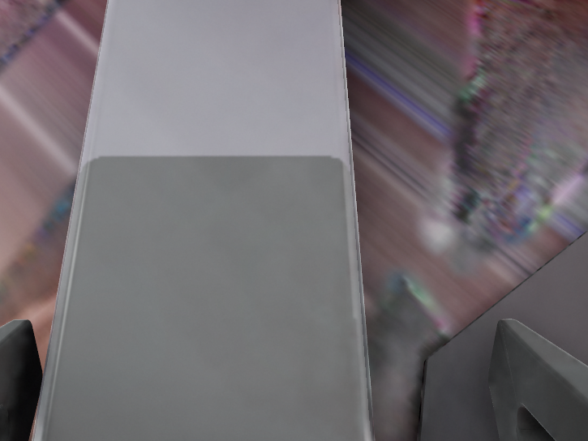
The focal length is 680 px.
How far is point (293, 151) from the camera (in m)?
0.13
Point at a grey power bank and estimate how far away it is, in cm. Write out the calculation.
Location: (262, 355)
Edge pixels: (69, 218), (361, 268)
Span in the image = √((361 - 69)² + (268 - 218)²) = 296 px
Real span ≈ 5.1 cm
Distance = focal length · real span / span in the image = 680 · 5.1 / 296 = 11.7 cm
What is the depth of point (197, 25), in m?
0.14
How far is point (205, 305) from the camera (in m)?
0.11
